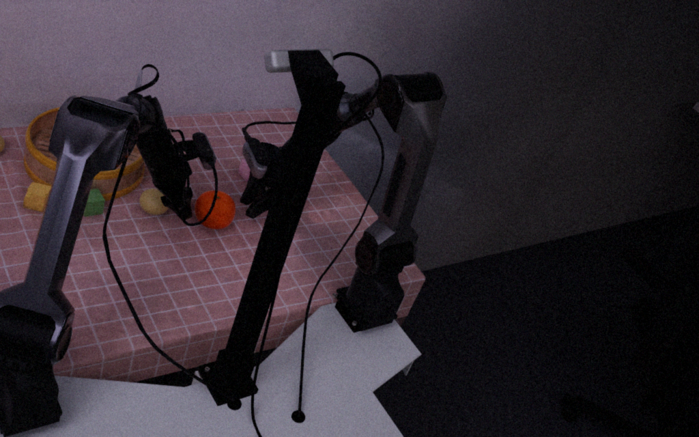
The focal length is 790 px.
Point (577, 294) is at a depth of 2.99 metres.
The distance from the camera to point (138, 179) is 1.53 metres.
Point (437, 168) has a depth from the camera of 2.45 metres.
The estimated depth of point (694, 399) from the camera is 1.95 metres.
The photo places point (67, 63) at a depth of 1.54 metres.
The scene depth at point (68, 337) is 1.05 metres.
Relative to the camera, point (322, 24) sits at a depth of 1.82 metres.
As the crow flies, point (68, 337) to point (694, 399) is 1.55 metres.
